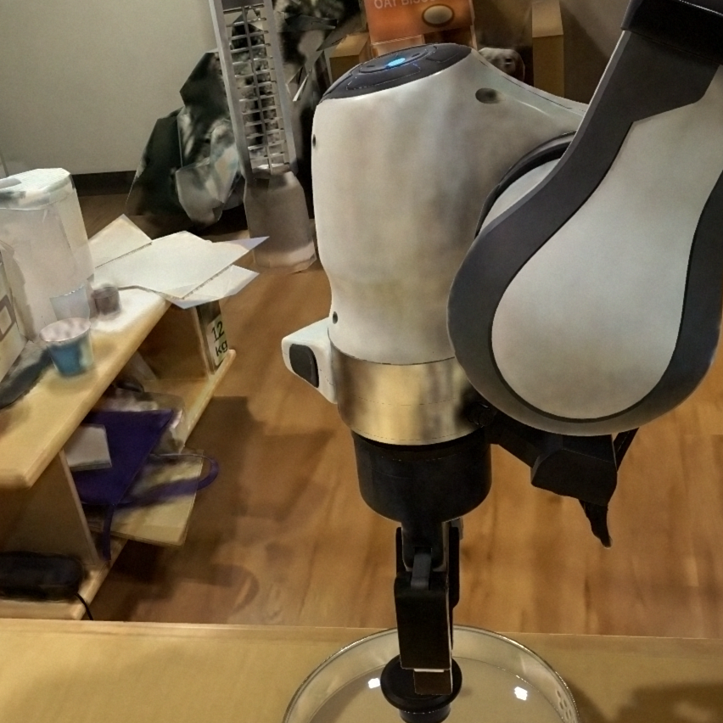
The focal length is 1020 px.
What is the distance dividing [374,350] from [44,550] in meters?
1.679

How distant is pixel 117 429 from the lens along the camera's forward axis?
217.7cm

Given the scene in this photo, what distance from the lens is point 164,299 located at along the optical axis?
231.5 cm

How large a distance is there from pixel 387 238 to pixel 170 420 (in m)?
1.816

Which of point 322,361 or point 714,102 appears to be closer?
point 714,102

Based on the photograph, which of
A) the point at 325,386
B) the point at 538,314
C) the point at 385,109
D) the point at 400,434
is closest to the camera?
the point at 538,314

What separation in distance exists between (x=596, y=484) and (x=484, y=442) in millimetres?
71

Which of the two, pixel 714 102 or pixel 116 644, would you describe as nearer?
pixel 714 102

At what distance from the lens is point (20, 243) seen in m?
2.097

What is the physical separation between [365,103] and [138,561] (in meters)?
1.900

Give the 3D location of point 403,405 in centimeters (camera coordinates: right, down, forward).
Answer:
(2.0, 2.1, 49.4)

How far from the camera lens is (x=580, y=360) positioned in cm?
36.5

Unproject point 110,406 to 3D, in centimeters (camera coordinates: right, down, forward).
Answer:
(-56.8, 10.1, 229.8)

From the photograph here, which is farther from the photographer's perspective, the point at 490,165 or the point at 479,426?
the point at 479,426

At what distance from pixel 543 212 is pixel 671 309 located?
2.21 inches

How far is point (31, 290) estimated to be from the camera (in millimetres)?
2140

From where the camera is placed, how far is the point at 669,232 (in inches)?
13.80

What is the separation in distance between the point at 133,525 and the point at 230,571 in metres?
0.232

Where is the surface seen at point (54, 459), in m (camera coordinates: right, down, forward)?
(-0.568, 0.182, 1.873)

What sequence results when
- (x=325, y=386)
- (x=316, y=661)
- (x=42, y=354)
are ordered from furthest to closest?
(x=42, y=354)
(x=316, y=661)
(x=325, y=386)

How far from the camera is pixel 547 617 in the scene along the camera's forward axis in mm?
1891

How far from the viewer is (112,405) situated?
2297 millimetres

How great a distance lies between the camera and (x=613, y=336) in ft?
1.181
